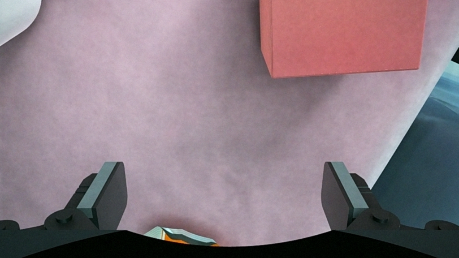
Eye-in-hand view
What offset, measured in the gripper's frame, separates the fingertips from point 244,206?
right: 1.3cm; down: 8.3cm; forward: 9.7cm

Distance of point 24,67 from the gripper fingertips?
16.4cm

wrist cam says up or down from the gripper axis for point 294,231?
down

How far should I advance the hand so its fingertips are level with point 294,231?
9.8cm

Point 294,231 - right of the hand or not? (Y/N)
Y

